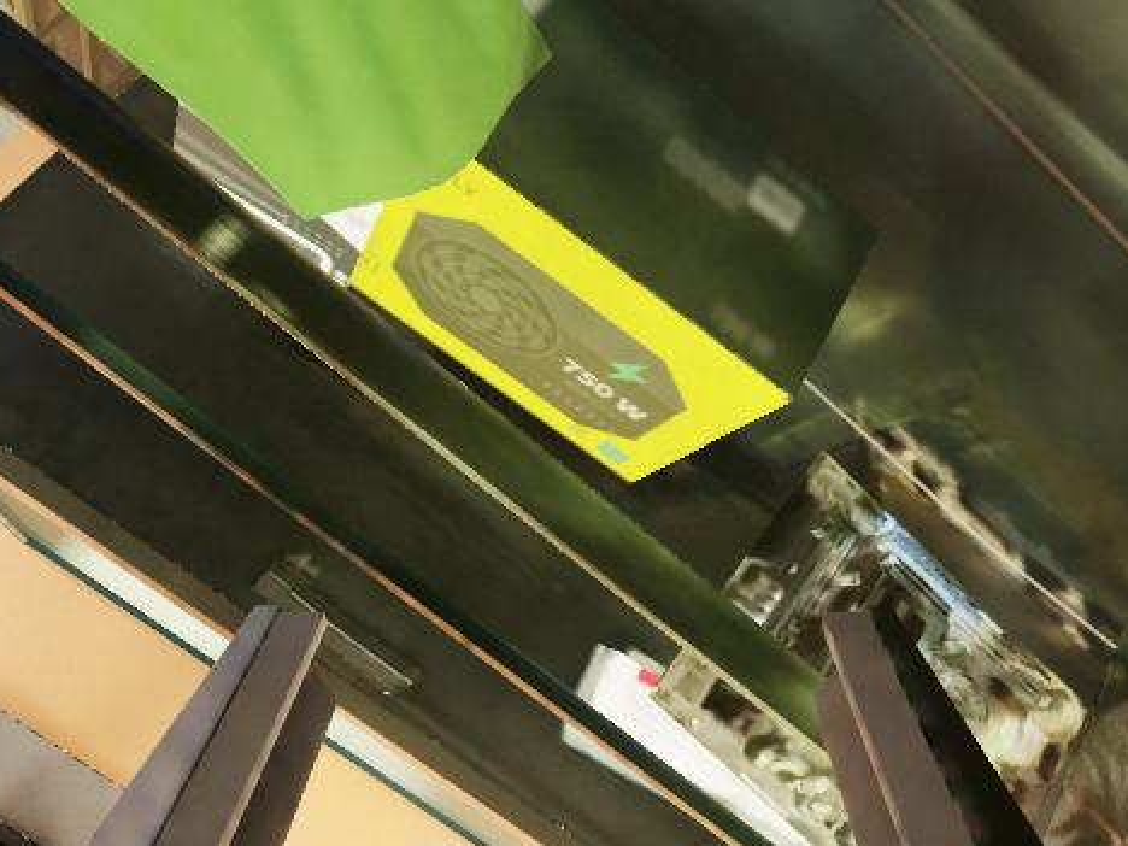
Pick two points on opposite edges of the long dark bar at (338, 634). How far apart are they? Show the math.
Actual size ≈ 13.3 cm
Opposite edges: (261, 576), (408, 686)
Apparent size = √((408 - 261)² + (686 - 576)²) = 184 px
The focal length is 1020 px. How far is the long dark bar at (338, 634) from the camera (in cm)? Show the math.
Distance = focal length × actual size / apparent size = 1020 × 13.3 / 184 = 73.7 cm
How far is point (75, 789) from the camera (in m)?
1.447
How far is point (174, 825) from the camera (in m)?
0.124
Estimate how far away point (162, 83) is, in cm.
28.1
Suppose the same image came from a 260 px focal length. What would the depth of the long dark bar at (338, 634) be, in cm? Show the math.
Distance = focal length × actual size / apparent size = 260 × 13.3 / 184 = 18.8 cm
